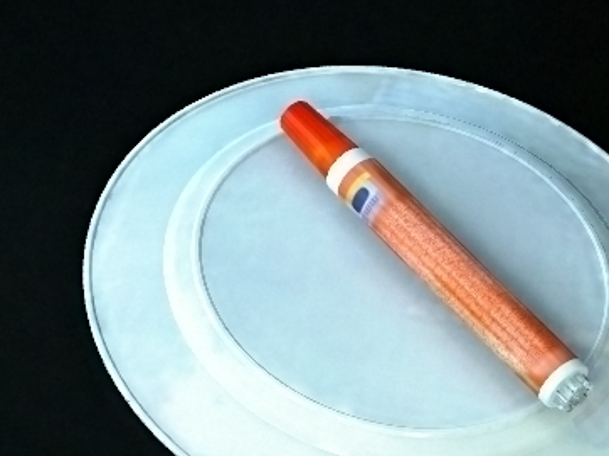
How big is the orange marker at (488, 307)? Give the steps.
Actual size ≈ 10.5 cm
Opposite edges: (339, 158), (582, 401)
Size in the image = √((582 − 339)² + (401 − 158)²) = 344 px
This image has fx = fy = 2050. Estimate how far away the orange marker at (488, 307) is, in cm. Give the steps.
Distance = focal length × actual size ÷ size in the image = 2050 × 10.5 ÷ 344 = 62.6 cm
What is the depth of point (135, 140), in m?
0.653
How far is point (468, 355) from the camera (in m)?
0.592
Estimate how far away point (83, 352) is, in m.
0.594
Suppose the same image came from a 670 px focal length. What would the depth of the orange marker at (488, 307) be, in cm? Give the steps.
Distance = focal length × actual size ÷ size in the image = 670 × 10.5 ÷ 344 = 20.5 cm
